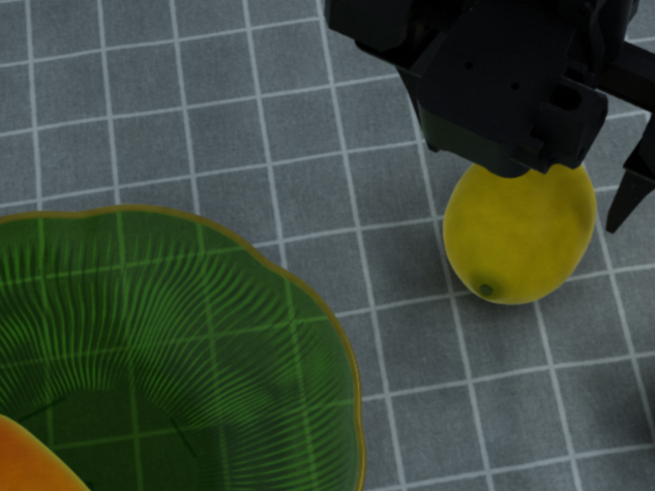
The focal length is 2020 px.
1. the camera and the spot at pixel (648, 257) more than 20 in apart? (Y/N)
Y
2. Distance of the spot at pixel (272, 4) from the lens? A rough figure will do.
approx. 41 in
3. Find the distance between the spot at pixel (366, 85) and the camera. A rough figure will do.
approx. 40 in
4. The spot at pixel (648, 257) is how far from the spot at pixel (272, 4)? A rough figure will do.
approx. 10 in
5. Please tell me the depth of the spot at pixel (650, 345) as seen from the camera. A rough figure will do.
approx. 36 in
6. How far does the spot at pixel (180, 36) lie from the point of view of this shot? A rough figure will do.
approx. 41 in
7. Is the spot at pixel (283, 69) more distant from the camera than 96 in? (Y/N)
N
